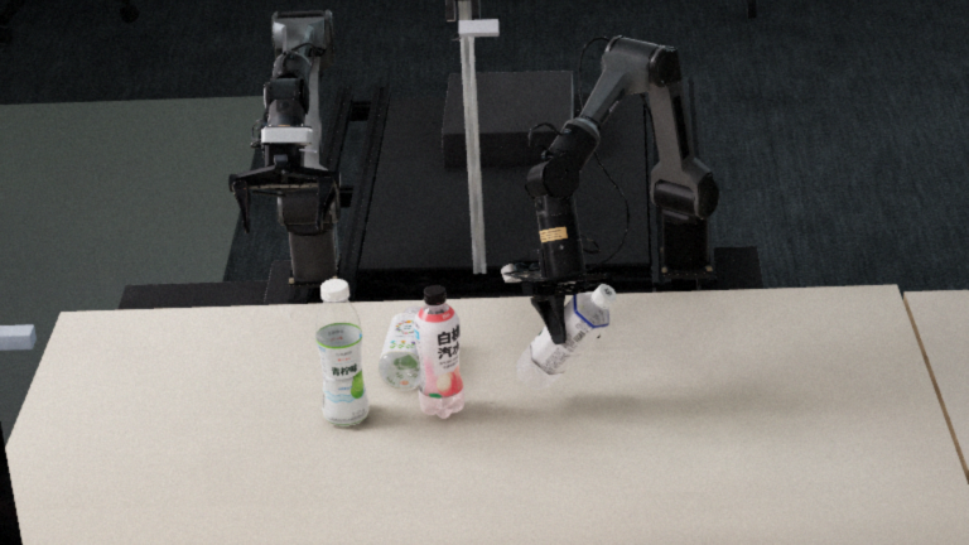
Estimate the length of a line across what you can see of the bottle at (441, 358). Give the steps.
True size ≈ 5.6 cm
Endpoints: (420, 360), (459, 358)
Apparent size = √((459 − 420)² + (360 − 358)²) = 39 px
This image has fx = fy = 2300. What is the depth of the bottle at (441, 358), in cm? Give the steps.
Depth = focal length × true size ÷ apparent size = 2300 × 5.6 ÷ 39 = 330.3 cm
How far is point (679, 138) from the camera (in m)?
3.53
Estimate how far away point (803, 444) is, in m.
3.27
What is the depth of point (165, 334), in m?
3.62
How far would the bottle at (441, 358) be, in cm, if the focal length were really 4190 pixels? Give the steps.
Depth = focal length × true size ÷ apparent size = 4190 × 5.6 ÷ 39 = 601.6 cm
